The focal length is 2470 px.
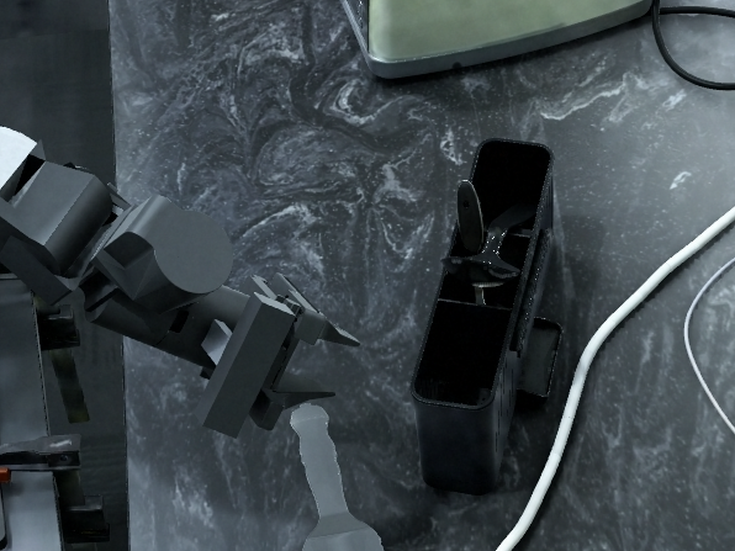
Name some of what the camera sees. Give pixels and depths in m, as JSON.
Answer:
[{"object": "black spoon", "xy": [484, 265], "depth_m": 1.759}, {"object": "black cable", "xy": [694, 10], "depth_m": 2.142}]

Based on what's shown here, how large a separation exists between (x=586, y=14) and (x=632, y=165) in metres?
0.150

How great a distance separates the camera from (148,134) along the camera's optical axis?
6.855 feet

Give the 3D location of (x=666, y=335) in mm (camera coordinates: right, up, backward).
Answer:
(234, -47, -1932)

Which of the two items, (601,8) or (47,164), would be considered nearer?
(47,164)

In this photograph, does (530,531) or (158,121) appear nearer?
(530,531)

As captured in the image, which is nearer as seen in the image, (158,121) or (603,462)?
(603,462)

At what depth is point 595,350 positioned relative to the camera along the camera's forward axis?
75.45 inches

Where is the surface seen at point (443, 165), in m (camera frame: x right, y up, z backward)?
(0.063, 0.091, -2.054)

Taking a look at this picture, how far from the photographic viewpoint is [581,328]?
6.364 feet

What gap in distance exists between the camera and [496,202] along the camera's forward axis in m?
1.974

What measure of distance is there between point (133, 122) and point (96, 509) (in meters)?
0.336

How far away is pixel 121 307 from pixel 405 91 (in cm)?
54.3

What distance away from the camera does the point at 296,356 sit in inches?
76.11

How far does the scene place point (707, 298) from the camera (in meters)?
1.954

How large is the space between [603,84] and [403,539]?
19.22 inches

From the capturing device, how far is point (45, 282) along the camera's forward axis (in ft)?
5.347

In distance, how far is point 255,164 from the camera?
6.769 ft
